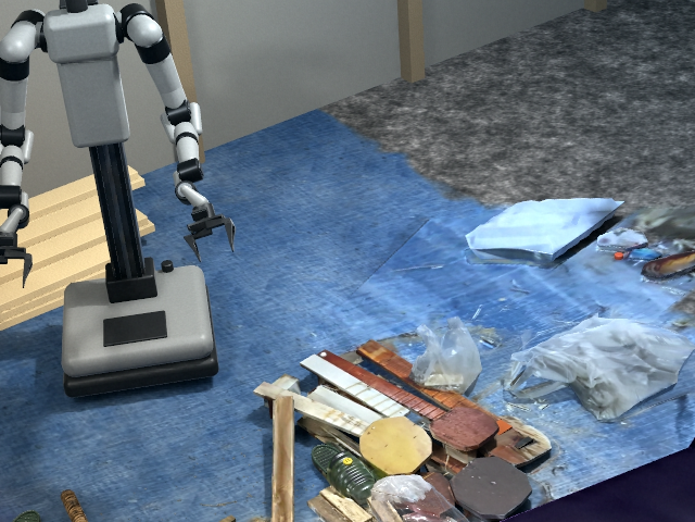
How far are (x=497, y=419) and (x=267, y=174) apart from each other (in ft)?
6.169

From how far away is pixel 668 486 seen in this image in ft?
9.052

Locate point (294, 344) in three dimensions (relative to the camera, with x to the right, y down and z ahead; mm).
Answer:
(-176, 277, 4343)

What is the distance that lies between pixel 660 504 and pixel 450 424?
1122 mm

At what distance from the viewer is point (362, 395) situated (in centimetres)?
395.5

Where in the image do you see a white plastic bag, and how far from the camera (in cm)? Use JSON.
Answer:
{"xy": [593, 350], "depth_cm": 399.3}

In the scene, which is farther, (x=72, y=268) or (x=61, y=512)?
(x=72, y=268)

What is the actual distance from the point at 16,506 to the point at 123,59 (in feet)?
6.782

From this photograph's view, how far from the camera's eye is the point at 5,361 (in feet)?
14.342

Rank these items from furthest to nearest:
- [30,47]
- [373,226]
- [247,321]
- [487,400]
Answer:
[373,226], [247,321], [487,400], [30,47]

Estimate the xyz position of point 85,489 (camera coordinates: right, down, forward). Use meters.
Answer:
(-0.765, 0.667, 3.797)

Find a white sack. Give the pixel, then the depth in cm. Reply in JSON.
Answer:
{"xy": [528, 236], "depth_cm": 462.0}

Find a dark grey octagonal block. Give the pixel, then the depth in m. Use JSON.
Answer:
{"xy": [485, 485], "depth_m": 3.618}

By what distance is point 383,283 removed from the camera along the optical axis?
4620mm

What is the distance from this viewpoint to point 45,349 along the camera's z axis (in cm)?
441.5

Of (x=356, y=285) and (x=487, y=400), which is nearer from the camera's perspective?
(x=487, y=400)

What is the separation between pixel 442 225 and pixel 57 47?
5.914ft

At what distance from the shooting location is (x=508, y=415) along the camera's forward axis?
3922mm

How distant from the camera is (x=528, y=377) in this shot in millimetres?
3961

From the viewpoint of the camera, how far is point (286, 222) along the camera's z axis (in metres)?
5.030

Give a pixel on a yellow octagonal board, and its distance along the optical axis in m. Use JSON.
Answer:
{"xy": [397, 451], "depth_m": 3.701}
